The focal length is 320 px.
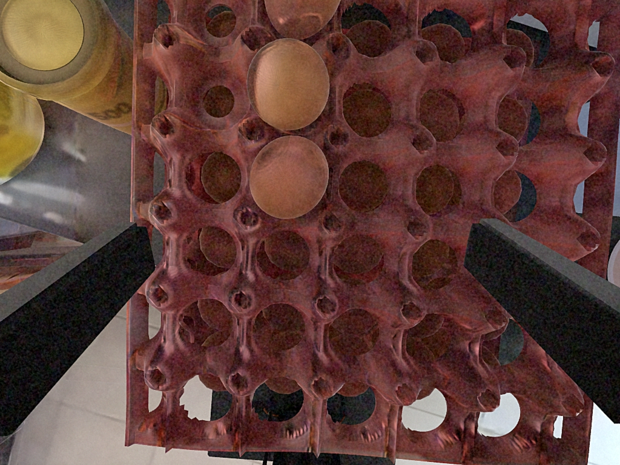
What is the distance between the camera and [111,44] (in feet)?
0.626

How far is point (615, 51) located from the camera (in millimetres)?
188

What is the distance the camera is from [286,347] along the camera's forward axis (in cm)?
22.8

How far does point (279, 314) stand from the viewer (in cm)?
21.6

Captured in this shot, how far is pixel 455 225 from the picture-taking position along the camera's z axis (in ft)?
0.624

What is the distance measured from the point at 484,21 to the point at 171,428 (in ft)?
1.026

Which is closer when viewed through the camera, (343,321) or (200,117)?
(200,117)

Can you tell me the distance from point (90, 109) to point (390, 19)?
0.211 metres

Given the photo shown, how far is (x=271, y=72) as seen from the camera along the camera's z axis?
14.7 centimetres

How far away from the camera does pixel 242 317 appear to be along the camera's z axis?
0.620 ft

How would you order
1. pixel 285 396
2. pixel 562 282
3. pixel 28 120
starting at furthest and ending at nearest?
pixel 285 396
pixel 28 120
pixel 562 282

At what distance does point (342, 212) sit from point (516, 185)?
0.128m

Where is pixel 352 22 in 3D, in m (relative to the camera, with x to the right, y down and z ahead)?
(0.043, -0.210, 0.315)

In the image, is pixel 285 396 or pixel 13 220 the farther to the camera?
pixel 285 396

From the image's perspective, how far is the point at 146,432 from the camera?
7.75 inches

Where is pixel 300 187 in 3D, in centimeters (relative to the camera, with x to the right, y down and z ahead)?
(-0.5, -2.2, 15.3)

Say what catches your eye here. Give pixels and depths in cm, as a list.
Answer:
- brown egg [280, 184]: 15.1 cm

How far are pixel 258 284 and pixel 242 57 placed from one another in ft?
0.419
